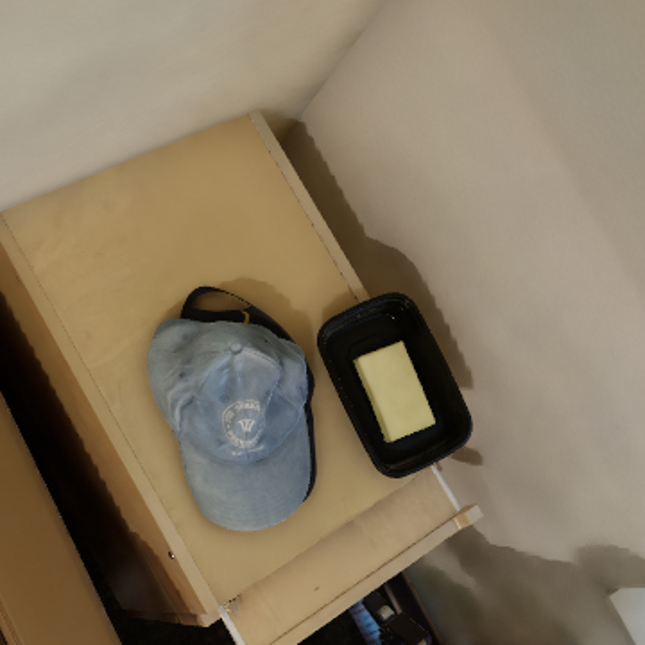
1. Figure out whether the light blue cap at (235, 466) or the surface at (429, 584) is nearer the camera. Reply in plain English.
That would be the light blue cap at (235, 466).
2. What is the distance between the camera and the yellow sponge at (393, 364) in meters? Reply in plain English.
1.4 m or so.
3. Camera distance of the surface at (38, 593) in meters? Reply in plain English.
The surface at (38, 593) sits about 1.3 m away.
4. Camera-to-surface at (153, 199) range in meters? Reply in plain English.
About 1.4 m.
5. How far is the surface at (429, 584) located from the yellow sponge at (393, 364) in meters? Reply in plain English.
About 0.7 m, straight-line.
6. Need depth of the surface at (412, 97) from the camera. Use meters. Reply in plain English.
Close to 1.4 m.
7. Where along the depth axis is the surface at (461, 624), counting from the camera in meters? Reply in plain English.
The surface at (461, 624) sits about 2.0 m away.
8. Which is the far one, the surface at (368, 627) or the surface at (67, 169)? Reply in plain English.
The more distant is the surface at (368, 627).
